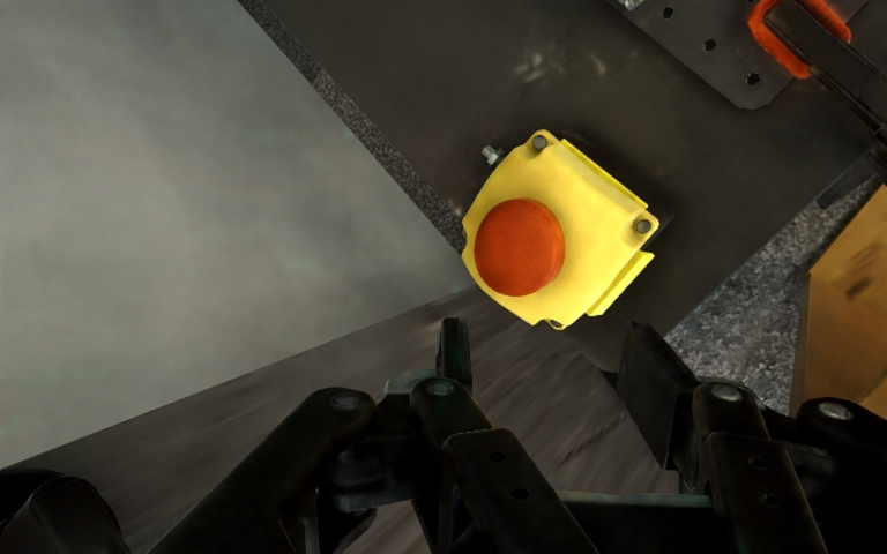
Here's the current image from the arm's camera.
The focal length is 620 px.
[request] Does the yellow emergency stop button have a width larger than 1.8 inches?
[reply] yes
